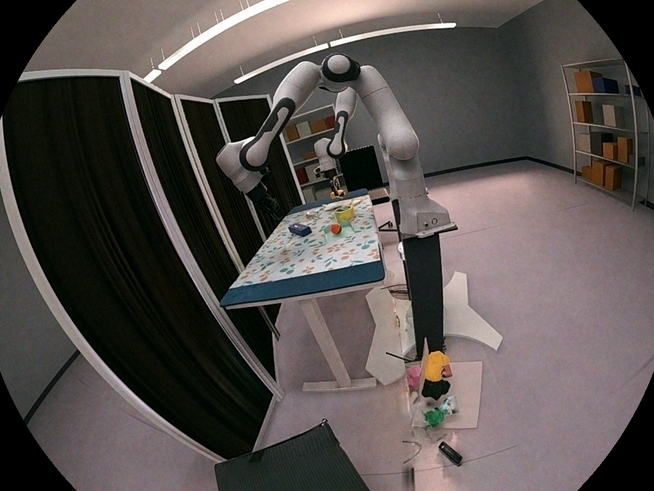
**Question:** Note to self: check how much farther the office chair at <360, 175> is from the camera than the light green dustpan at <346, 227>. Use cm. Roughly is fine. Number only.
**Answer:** 150

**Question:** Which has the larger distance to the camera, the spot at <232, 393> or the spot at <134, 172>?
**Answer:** spot at <232, 393>

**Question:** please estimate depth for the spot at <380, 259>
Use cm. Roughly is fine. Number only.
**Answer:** 78

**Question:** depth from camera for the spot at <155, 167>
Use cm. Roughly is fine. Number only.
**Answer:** 72

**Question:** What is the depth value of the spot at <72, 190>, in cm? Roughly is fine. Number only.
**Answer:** 38

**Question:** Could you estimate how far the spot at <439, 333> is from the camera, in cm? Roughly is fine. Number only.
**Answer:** 104

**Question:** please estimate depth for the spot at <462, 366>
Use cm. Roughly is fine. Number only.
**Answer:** 100

